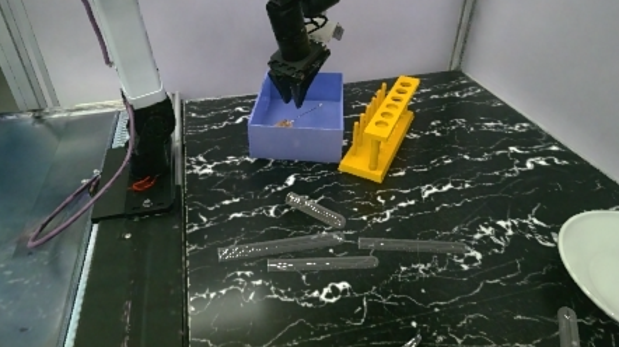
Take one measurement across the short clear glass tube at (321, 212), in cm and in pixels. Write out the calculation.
True size ≈ 10.0 cm
Edge pixels: (287, 196), (345, 224)
Size in pixels = sqrt((345 - 287)^2 + (224 - 196)^2) = 64 px
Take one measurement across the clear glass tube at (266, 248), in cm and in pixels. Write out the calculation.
True size ≈ 17.4 cm
Edge pixels: (218, 255), (344, 237)
Size in pixels = sqrt((344 - 218)^2 + (255 - 237)^2) = 127 px
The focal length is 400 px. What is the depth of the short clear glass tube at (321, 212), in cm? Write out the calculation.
Depth = focal length * true size / size in pixels = 400 * 10.0 / 64 = 62.5 cm
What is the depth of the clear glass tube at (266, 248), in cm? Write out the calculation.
Depth = focal length * true size / size in pixels = 400 * 17.4 / 127 = 54.8 cm
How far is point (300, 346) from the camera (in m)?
0.447
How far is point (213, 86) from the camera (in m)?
0.977
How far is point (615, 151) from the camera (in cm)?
71.3
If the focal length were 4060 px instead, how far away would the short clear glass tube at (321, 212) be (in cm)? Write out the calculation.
Depth = focal length * true size / size in pixels = 4060 * 10.0 / 64 = 634.4 cm
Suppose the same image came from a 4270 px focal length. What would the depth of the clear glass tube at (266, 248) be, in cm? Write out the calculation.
Depth = focal length * true size / size in pixels = 4270 * 17.4 / 127 = 585.0 cm
